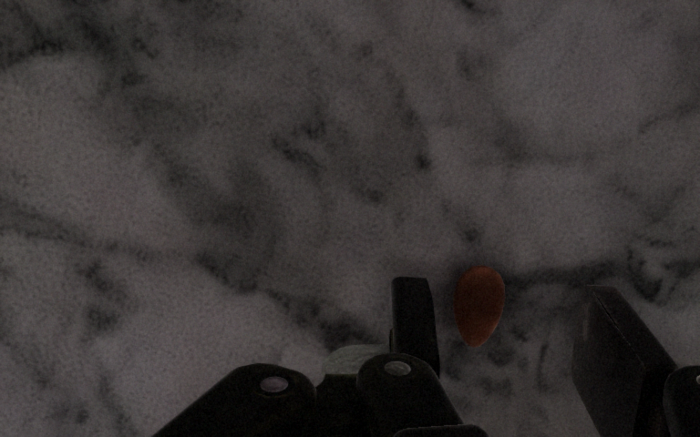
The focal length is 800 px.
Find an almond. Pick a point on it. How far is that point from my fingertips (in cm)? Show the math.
Where the fingertips would meet: at (497, 322), depth ≈ 16.7 cm
Almond: at (472, 315), depth ≈ 17.3 cm
Ahead = object depth - fingertip depth = 17.3 - 16.7 = 0.6 cm
Right of the fingertips ≈ -0.4 cm
Down from the fingertips ≈ -0.1 cm
Total distance = √(ahead² + right² + down²) = √(0.6² + (-0.4)² + (-0.1)²) = 0.7 cm
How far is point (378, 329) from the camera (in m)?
0.18
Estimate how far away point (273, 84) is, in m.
0.17
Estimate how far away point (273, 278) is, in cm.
18.1
